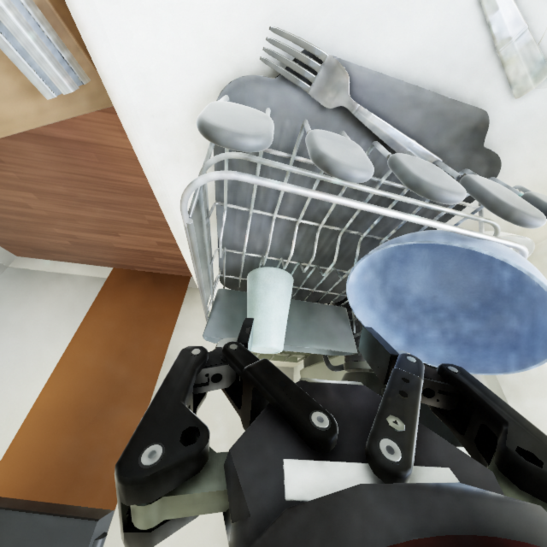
Operator: Given the spot at 67,179 and the dish rack @ 326,196, return the one farther from the camera.
Robot: the spot at 67,179
Operator: Work out whether the spot at 390,105 or the spot at 500,446 is the more distant one.
Robot: the spot at 390,105
Operator: So how far is the dish rack @ 326,196 from the spot at 438,401?
Robot: 0.133 meters
Operator: How much distance separates the camera from the spot at 474,463?
Robot: 0.062 meters
Operator: Say how far the spot at 67,179 is from the spot at 390,105.
Robot: 1.955 meters
